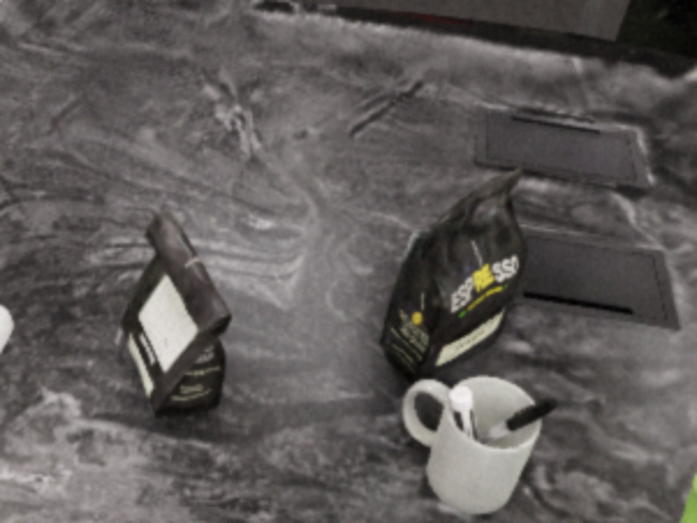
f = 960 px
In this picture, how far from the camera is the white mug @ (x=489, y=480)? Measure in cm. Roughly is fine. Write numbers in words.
Eighty-three centimetres

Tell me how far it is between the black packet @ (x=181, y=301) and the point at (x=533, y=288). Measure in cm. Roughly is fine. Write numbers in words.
Forty-three centimetres

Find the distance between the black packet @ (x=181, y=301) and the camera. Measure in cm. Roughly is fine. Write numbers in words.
Eighty-seven centimetres

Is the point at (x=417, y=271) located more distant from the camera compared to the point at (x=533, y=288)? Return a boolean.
False

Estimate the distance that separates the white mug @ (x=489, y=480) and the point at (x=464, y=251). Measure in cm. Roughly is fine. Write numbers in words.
Twenty-one centimetres

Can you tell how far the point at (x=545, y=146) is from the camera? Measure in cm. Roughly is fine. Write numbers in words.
One hundred thirty-one centimetres

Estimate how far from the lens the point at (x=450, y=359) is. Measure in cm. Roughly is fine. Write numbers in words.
Ninety-six centimetres

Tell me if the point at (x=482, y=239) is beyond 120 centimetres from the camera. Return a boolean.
False

